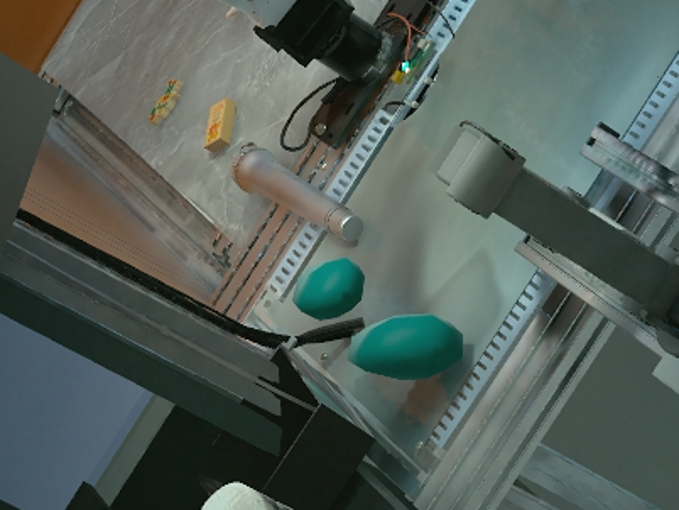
> Estimate how far from the lens the small yellow block located at x=217, y=130 is. I need it in feet.
9.7
> Now find how far the spot at pixel x=326, y=90 is from the small yellow block located at x=217, y=130. I need it in feet.
0.6
> I'd like the distance from the camera to the spot at pixel x=293, y=141. I need it in feet.
9.4
> The spot at pixel x=83, y=208 — depth? I need it in feet.
9.7
